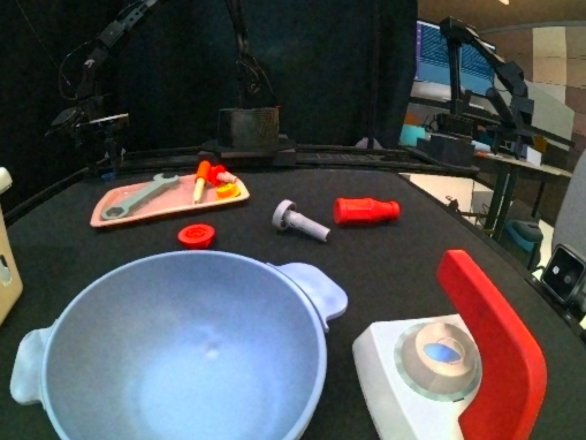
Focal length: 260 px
From the camera, how far is the blue container at (x=199, y=346)? No need to be exact.
Approximately 13 centimetres.

Tell me whether the toy nut at (x=233, y=191) is closer to the camera than the toy fastener at (x=281, y=215). Write 1 for yes and 0 for no.
0

how far between the toy fastener at (x=281, y=215) and the blue container at (x=199, y=346)
No need to be exact.
About 15 centimetres apart.

I'd like to know the distance between the toy wrench at (x=142, y=194) and the toy screw at (x=215, y=179). No need to be exact.
I'd say 12 centimetres.

Depth of the toy wrench at (x=142, y=194) from the viewer? No need to be exact.
It's 32 centimetres away.

How far is the red ring at (x=203, y=232) away from the toy nut at (x=233, y=191)? No need to be exact.
About 11 centimetres.

Which is nearer to us in this shot, the red toy bottle at (x=345, y=215) or the spot at pixel (x=157, y=85)?
The red toy bottle at (x=345, y=215), by the look of it.

Depth estimate for the red ring at (x=203, y=232), please. No need to be exact.
24 centimetres from the camera.

